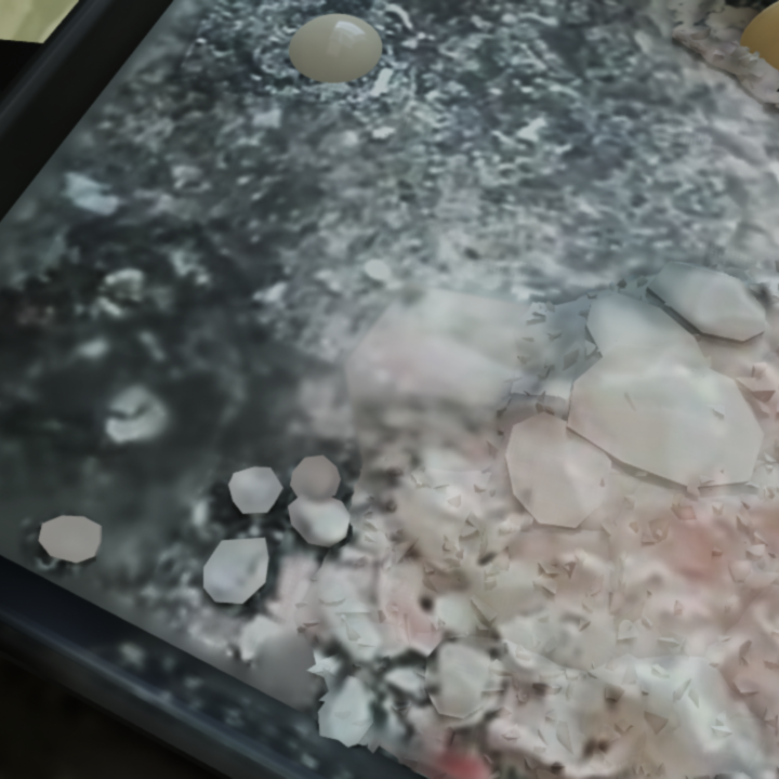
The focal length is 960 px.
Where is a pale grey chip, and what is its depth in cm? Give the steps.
Pixel: (223, 577)
Opposite edges: (236, 538), (236, 603)
Size in the image = 603 − 538 = 65 px
True size ≈ 1.6 cm
Distance = focal length × true size ÷ size in the image = 960 × 1.6 ÷ 65 = 23.6 cm
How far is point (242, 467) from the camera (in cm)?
24.1
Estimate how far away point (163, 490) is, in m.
0.239
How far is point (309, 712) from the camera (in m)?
0.213
